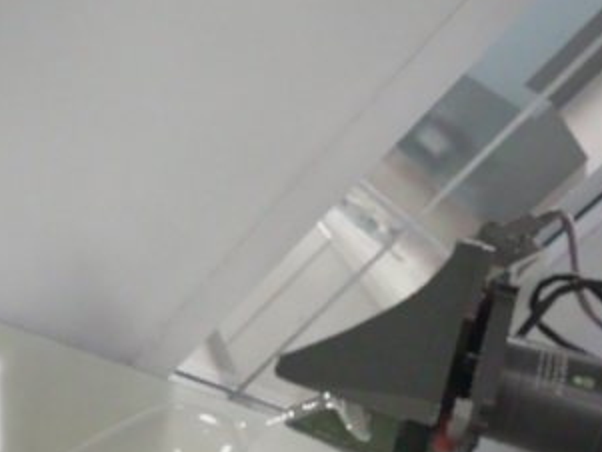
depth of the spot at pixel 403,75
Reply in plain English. About 61.8cm from the camera.
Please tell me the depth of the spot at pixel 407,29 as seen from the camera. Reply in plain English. The camera is 59.6cm from the spot at pixel 407,29.
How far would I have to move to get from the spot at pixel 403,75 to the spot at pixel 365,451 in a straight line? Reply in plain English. It's about 39.4cm.
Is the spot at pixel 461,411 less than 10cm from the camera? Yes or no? No
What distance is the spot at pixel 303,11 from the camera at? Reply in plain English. Maybe 54.0cm.
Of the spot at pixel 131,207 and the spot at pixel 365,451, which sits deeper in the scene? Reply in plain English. The spot at pixel 131,207 is further away.
